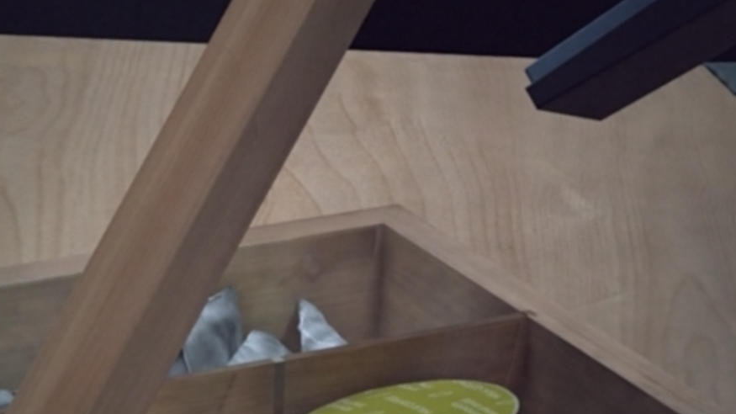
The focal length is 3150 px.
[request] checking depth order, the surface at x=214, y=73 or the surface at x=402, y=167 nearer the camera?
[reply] The surface at x=214, y=73 is closer.
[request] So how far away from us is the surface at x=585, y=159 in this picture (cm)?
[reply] The camera is 111.0 cm from the surface at x=585, y=159.
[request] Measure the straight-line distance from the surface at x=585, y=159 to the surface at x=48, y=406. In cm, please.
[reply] 58.9 cm
